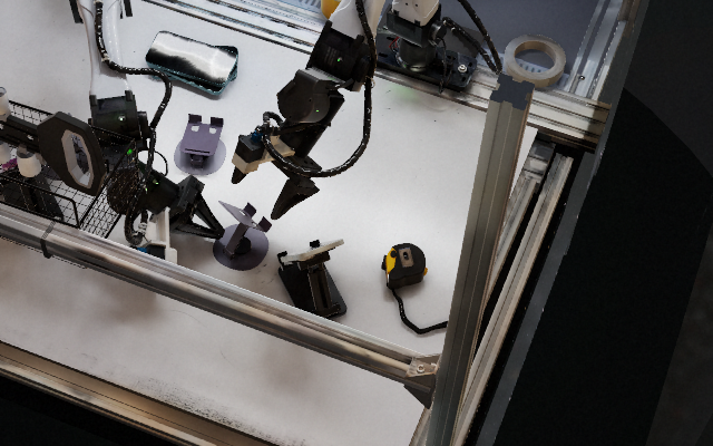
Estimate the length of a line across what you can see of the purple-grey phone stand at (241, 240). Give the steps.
Actual span ≈ 10.3 cm
Edge pixels: (238, 270), (246, 204)
Span in pixels = √((246 - 238)² + (270 - 204)²) = 66 px
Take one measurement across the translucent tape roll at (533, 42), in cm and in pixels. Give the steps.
Actual span ≈ 10.6 cm
Edge pixels: (504, 50), (563, 69)
Span in pixels = √((563 - 504)² + (69 - 50)²) = 62 px
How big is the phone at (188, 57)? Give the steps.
Actual span ≈ 14.7 cm
Edge pixels: (150, 45), (231, 71)
Span in pixels = √((231 - 150)² + (71 - 45)²) = 85 px
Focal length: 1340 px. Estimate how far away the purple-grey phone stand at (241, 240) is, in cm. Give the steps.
Distance from the camera = focal length · actual span / span in pixels = 1340 · 10.3 / 66 = 209.1 cm
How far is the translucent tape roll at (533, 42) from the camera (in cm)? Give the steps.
Distance from the camera = focal length · actual span / span in pixels = 1340 · 10.6 / 62 = 229.1 cm
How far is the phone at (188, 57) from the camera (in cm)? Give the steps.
Distance from the camera = focal length · actual span / span in pixels = 1340 · 14.7 / 85 = 231.7 cm
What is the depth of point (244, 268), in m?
2.050
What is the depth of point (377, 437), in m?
1.896
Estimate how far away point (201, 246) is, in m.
2.071
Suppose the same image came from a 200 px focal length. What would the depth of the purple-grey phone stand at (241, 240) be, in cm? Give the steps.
Distance from the camera = focal length · actual span / span in pixels = 200 · 10.3 / 66 = 31.2 cm
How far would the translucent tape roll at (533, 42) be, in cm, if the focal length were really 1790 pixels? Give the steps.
Distance from the camera = focal length · actual span / span in pixels = 1790 · 10.6 / 62 = 306.0 cm
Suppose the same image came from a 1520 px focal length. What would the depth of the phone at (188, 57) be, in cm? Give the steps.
Distance from the camera = focal length · actual span / span in pixels = 1520 · 14.7 / 85 = 262.9 cm
